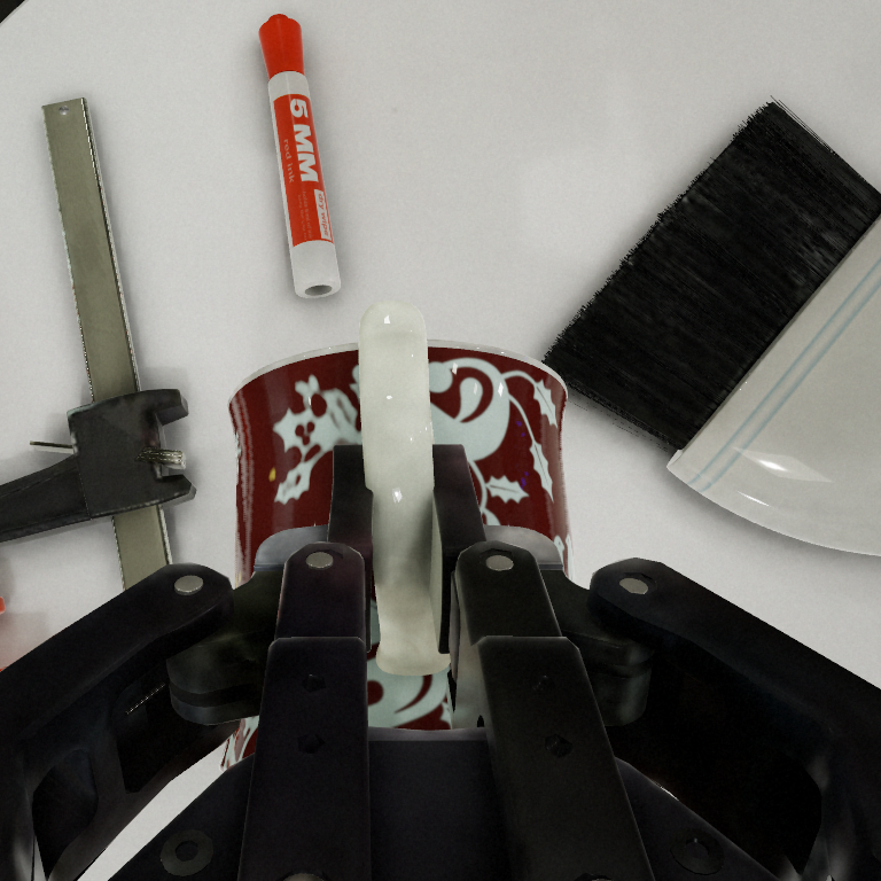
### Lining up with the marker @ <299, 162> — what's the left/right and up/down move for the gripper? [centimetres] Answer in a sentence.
You point straight at the marker @ <299, 162> after moving 3.1 centimeters to the left and 2.8 centimeters up.

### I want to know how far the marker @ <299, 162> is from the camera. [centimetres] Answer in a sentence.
Judging by eye, the marker @ <299, 162> is 35.0 centimeters from the camera.

